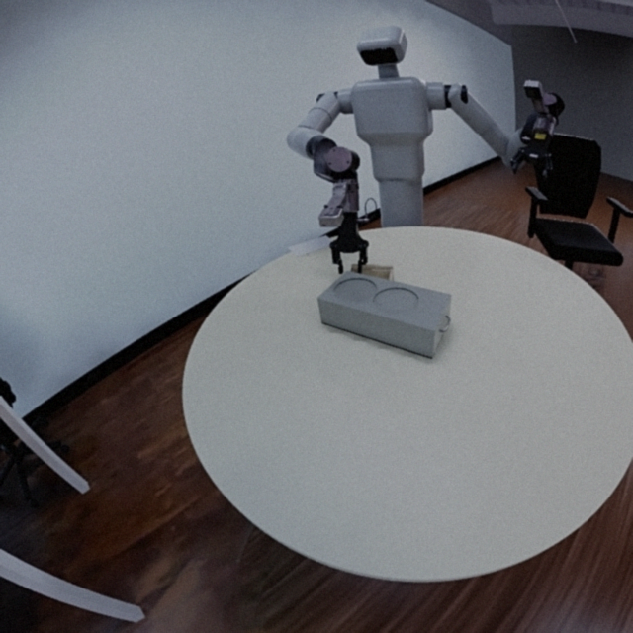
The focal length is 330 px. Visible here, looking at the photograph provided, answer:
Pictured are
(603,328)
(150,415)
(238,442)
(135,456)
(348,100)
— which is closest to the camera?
(238,442)

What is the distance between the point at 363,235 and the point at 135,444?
143.7cm

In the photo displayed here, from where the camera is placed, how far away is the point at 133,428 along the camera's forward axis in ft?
4.84

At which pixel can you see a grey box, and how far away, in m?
(364,316), 0.616 m

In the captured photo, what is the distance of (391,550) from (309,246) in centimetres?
89.4

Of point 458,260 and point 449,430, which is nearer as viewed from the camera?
point 449,430

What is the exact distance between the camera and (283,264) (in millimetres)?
973

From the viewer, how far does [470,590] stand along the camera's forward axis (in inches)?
27.81

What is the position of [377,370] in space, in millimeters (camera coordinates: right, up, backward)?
(108, -96, -574)

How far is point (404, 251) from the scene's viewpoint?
926mm

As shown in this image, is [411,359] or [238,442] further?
[411,359]

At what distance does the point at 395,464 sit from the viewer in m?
0.42

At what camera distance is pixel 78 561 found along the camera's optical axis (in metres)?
0.86

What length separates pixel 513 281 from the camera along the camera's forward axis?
28.51 inches

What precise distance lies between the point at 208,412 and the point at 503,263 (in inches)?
32.10

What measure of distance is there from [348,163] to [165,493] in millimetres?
1393

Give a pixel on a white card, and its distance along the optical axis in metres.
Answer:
[313, 245], 1.050 metres

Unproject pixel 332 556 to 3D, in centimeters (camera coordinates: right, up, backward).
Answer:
(2.0, -29.2, -32.7)

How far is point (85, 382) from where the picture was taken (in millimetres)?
1747
